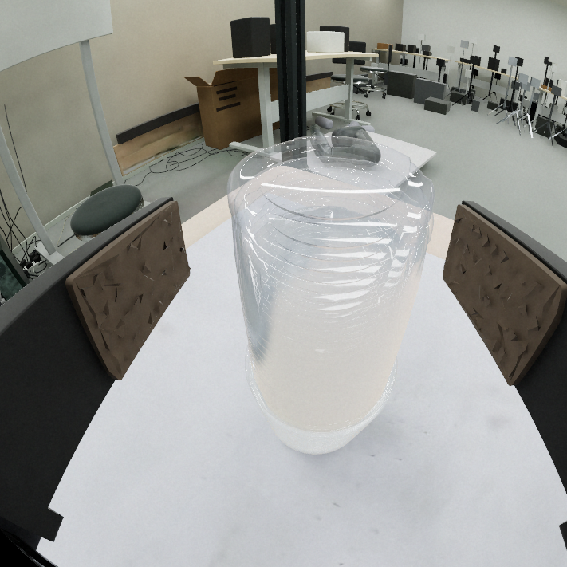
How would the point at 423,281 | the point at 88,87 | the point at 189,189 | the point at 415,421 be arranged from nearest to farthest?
the point at 415,421
the point at 423,281
the point at 88,87
the point at 189,189

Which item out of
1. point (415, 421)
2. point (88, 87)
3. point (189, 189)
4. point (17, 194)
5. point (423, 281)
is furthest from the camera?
point (189, 189)

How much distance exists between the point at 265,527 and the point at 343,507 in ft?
0.171

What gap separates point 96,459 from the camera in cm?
17.1

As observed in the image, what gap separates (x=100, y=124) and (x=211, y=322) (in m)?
1.567

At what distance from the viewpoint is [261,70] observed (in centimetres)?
146.5

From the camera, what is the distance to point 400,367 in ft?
0.714

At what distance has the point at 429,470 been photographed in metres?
0.158

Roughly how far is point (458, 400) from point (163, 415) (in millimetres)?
231

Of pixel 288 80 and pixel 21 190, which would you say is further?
pixel 21 190

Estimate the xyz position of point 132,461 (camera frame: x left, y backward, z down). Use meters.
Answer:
(0.117, -0.174, 0.140)

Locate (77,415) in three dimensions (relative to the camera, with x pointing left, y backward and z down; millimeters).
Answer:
(38, -40, 25)

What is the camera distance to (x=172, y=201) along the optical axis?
75 mm

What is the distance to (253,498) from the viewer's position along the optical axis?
0.523ft

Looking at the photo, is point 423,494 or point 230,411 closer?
point 423,494

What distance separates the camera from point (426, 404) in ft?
0.631

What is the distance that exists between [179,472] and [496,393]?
25.4 cm

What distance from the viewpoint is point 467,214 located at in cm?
6.3

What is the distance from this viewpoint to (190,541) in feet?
0.446

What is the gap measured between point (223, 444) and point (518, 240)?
0.212 meters

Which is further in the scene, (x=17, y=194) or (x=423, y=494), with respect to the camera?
(x=17, y=194)

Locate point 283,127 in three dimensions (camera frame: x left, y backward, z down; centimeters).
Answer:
(0.8, -101.4, -60.9)

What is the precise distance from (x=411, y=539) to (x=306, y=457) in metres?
0.098
